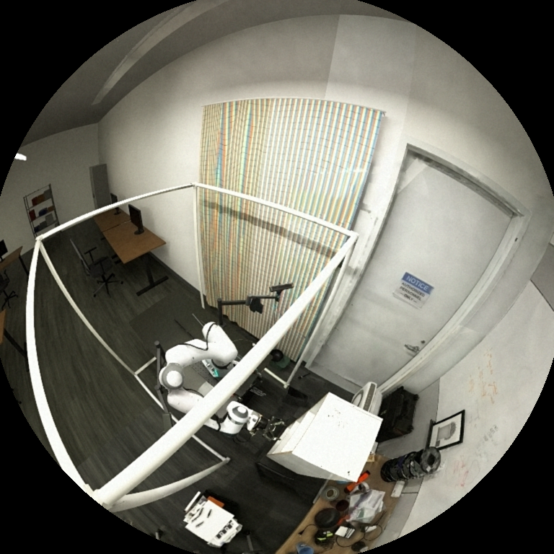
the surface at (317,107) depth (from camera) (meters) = 0.880
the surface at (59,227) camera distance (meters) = 0.666
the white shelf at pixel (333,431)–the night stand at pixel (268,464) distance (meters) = 0.933
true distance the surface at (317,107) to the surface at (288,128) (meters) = 0.243
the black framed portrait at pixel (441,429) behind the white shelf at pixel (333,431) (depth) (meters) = 0.185
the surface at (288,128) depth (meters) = 1.047
